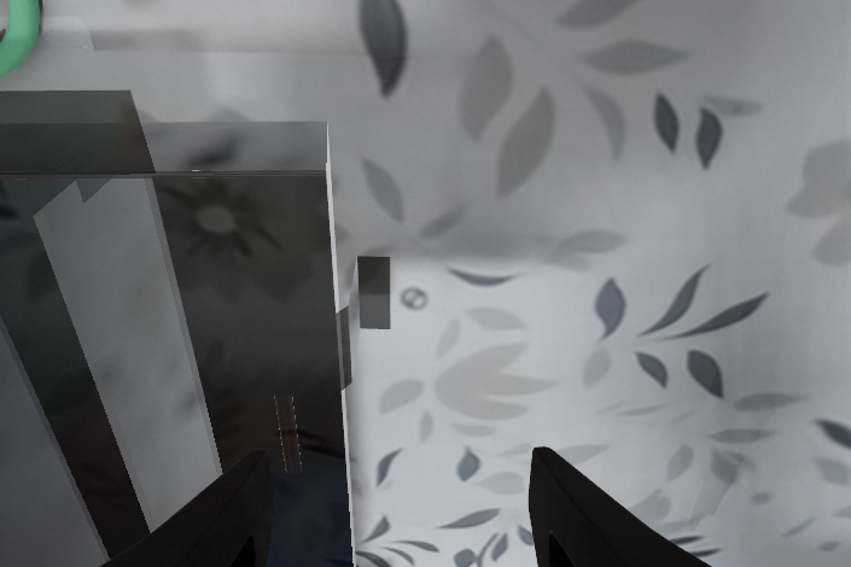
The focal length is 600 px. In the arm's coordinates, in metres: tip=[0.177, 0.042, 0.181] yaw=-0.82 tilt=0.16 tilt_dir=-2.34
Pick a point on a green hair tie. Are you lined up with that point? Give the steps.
Green hair tie: pixel (18, 28)
Where the gripper would land: (395, 219)
Gap right in the image ≈ -0.097 m
Gap up in the image ≈ 0.063 m
Image right, in the arm's axes = (cos(yaw), sin(yaw)) = (cos(-0.82), sin(-0.82)) = (0.682, -0.731)
Image up, in the arm's axes = (-sin(yaw), cos(yaw)) = (0.731, 0.682)
Move = gap right × image right + gap up × image up = -0.097 × (0.682, -0.731) + 0.063 × (0.731, 0.682) = (-0.020, 0.114) m
Goal = tip + move = (0.177, 0.042) + (-0.020, 0.114) = (0.157, 0.156) m
Length of the move = √((-0.020)² + 0.114²) = 0.116 m
Lined up (within 0.02 m)? 0.116 ≥ 0.02, so no
